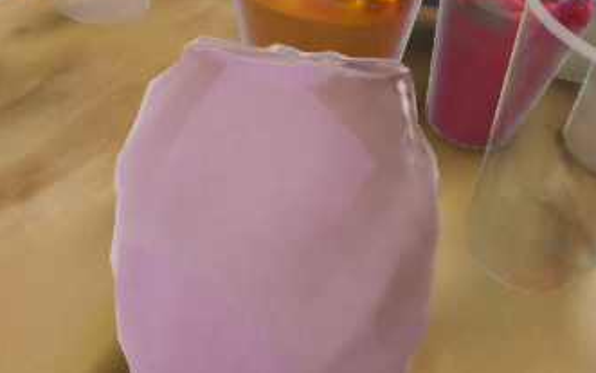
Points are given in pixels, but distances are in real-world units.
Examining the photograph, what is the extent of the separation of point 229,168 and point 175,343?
1.35 inches

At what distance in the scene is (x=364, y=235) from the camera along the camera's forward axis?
0.080 meters

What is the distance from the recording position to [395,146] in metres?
0.085

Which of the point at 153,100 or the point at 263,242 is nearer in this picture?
the point at 263,242

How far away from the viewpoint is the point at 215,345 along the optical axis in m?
0.082

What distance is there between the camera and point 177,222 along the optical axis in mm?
81

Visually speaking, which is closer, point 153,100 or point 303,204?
point 303,204

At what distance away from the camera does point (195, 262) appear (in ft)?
0.262

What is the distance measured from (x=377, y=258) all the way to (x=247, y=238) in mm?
24

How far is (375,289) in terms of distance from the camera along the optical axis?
8.1 cm

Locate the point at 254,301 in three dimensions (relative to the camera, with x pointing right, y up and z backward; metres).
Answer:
(-0.007, -0.020, -0.078)

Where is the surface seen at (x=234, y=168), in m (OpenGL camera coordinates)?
(-0.010, 0.003, -0.077)

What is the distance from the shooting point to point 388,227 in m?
0.082

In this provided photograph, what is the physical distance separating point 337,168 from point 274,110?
0.015m

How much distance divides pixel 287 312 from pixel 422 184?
3.6 cm

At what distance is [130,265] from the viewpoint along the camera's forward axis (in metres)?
0.090

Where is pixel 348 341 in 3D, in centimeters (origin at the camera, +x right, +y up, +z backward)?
(1.0, -2.9, -8.2)

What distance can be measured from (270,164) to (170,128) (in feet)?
0.069

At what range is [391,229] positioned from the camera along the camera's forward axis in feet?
0.271
